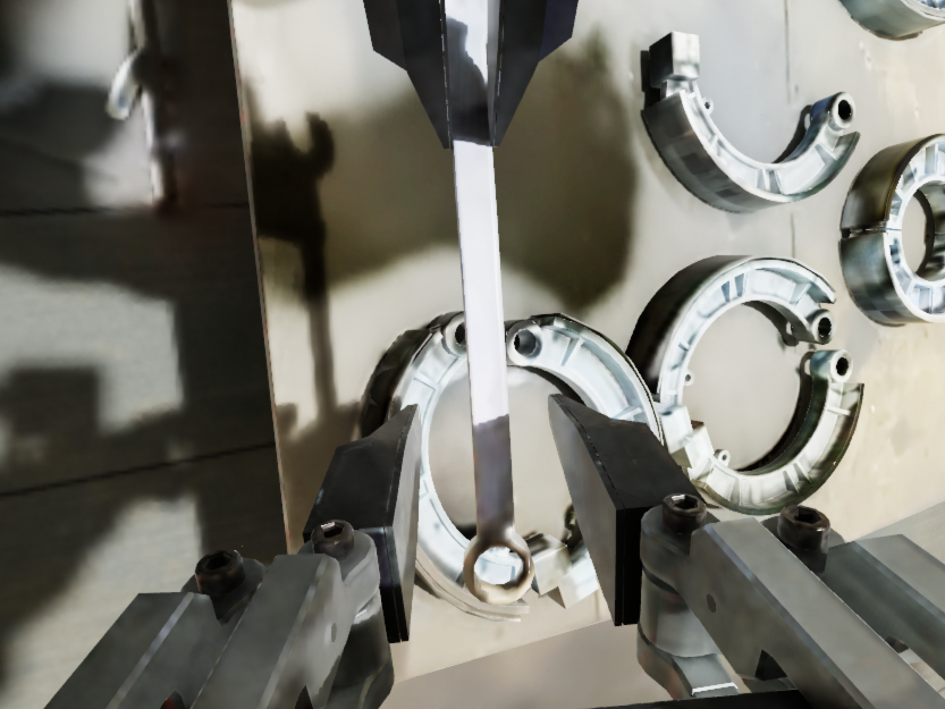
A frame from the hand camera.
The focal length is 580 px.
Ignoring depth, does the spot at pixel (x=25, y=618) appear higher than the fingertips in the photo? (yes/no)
No.

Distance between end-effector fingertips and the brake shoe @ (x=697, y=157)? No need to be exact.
19 centimeters.

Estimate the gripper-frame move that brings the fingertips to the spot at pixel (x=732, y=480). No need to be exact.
13 centimeters to the right, 9 centimeters down and 12 centimeters forward.

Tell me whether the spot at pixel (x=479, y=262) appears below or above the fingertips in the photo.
Above.

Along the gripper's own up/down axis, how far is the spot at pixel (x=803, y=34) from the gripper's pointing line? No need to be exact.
12 centimeters up.

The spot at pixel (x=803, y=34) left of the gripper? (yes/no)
No.

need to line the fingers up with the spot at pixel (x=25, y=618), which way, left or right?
Left.

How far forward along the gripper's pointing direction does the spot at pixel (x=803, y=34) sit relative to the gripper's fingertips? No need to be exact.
22 centimeters.

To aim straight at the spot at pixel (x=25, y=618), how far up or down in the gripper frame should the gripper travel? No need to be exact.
23 centimeters down.

